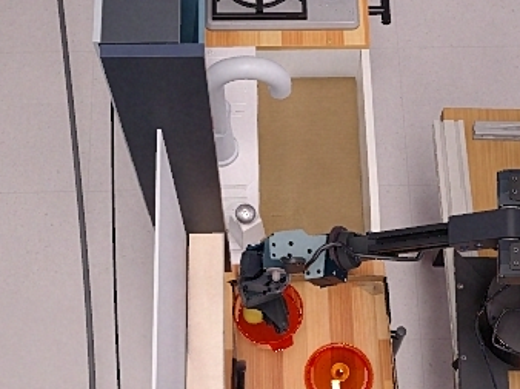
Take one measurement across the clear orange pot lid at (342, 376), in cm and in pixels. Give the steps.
Physical size ≈ 8.4 cm
Edge pixels: (305, 376), (373, 376)
Size in pixels = 373 − 305 = 68 px
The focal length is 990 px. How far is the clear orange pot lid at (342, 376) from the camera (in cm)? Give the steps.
Distance from the camera = focal length × physical size / size in pixels = 990 × 8.4 / 68 = 122.3 cm
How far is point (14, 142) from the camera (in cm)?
189.3
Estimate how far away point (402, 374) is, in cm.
176.1
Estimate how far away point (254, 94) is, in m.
1.349
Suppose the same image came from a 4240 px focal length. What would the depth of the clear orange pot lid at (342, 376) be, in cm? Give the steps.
Distance from the camera = focal length × physical size / size in pixels = 4240 × 8.4 / 68 = 523.8 cm
